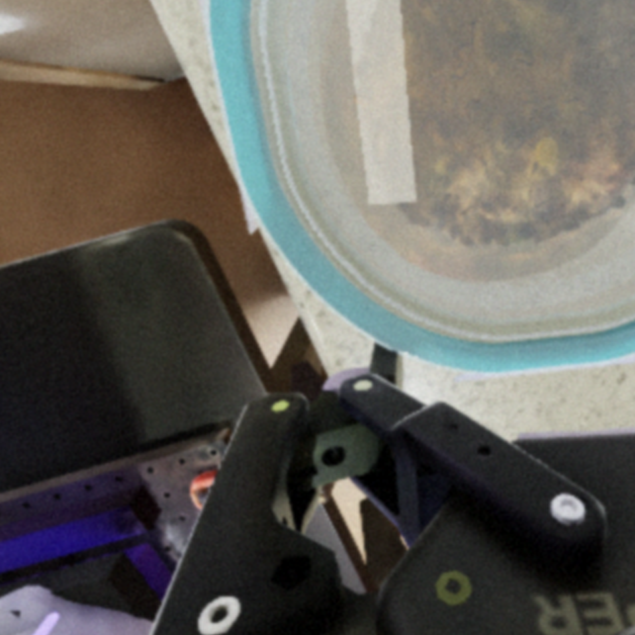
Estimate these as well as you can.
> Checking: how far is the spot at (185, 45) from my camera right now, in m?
approximately 0.192 m
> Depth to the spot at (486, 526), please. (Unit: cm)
approximately 7.4 cm
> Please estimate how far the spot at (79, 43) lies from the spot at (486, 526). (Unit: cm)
approximately 78.2 cm
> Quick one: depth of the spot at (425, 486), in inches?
approximately 3.8 in
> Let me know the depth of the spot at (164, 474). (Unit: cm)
approximately 41.4 cm
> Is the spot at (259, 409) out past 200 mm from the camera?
no
